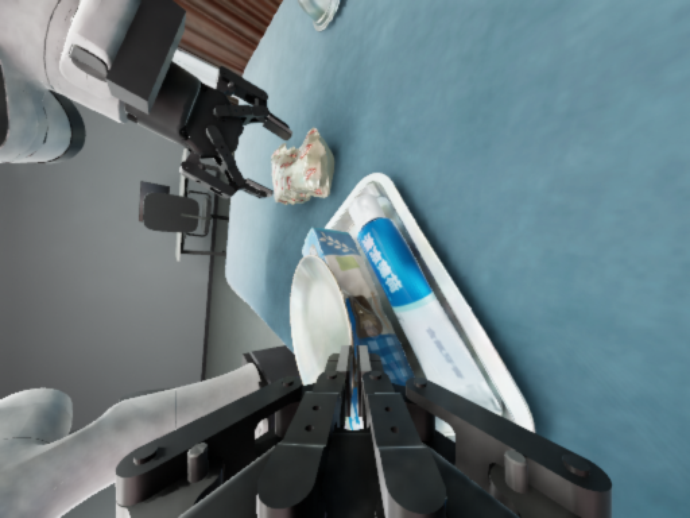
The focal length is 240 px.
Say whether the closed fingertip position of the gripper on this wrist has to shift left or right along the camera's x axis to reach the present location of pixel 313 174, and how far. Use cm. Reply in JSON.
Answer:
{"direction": "left", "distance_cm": 4.7}

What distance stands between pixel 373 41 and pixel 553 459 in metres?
0.363

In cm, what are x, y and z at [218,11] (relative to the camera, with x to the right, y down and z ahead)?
(-31.8, -62.4, 59.7)

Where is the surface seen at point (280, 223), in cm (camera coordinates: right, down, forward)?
(-12.4, -6.9, 45.8)

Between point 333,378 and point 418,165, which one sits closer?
point 333,378

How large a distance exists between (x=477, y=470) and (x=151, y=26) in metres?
0.341

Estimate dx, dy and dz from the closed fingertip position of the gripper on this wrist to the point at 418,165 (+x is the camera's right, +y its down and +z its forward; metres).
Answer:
(0.060, -0.148, 0.069)

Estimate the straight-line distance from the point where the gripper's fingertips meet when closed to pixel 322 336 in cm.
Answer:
7.9

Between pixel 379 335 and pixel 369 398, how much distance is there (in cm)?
12.6

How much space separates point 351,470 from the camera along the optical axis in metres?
0.061

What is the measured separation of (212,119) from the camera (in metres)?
0.277

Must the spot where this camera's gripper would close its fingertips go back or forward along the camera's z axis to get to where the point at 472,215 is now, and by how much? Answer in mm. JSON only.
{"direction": "forward", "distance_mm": 30}

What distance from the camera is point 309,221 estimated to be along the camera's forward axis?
368mm

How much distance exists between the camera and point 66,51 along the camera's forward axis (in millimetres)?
178

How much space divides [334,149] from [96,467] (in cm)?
54.7

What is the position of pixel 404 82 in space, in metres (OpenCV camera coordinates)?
(0.058, -0.170, 0.229)

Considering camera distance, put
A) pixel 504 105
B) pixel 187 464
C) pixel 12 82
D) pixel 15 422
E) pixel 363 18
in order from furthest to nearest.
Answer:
pixel 15 422 → pixel 363 18 → pixel 12 82 → pixel 504 105 → pixel 187 464

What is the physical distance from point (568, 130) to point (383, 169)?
0.143m

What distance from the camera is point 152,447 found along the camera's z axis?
0.217 ft

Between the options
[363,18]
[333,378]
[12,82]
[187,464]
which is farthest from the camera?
[363,18]

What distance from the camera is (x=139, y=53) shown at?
18.7 centimetres

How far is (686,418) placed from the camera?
10.0 centimetres

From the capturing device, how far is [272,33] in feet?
1.799

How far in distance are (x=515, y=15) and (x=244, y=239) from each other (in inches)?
25.42

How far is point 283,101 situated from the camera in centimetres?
47.6

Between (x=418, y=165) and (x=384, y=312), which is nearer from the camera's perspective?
(x=418, y=165)

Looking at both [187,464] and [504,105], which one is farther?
[504,105]
